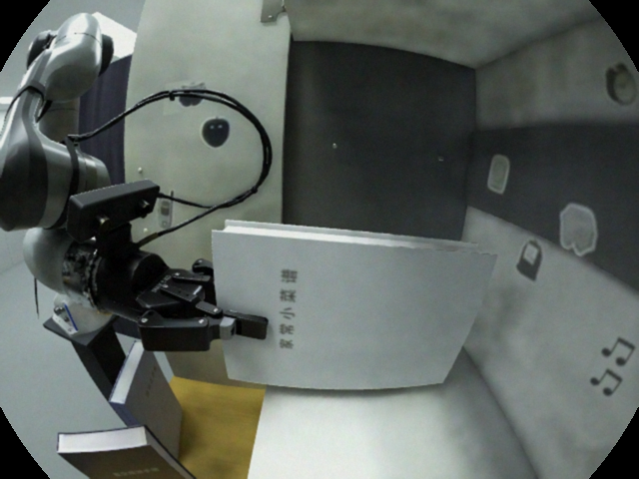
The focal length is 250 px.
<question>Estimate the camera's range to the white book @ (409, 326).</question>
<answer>0.206 m</answer>
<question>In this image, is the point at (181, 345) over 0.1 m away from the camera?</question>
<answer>yes</answer>
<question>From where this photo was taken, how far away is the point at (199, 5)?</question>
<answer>0.219 m</answer>
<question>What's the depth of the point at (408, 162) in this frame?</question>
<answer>0.330 m</answer>
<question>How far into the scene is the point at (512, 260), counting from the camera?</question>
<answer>0.237 m</answer>
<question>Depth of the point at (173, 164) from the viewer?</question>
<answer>0.299 m</answer>
